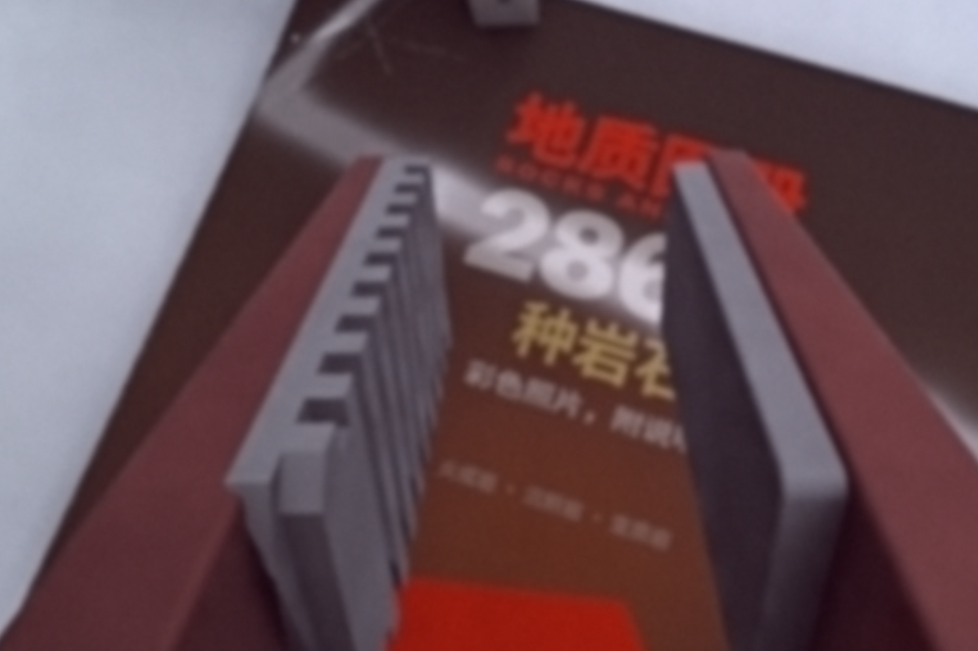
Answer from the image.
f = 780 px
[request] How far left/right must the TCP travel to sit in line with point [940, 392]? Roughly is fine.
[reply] 9 centimetres right
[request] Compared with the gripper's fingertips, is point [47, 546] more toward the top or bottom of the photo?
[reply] bottom
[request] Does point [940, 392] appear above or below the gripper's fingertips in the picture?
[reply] below
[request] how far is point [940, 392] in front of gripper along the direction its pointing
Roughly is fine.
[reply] 8 centimetres
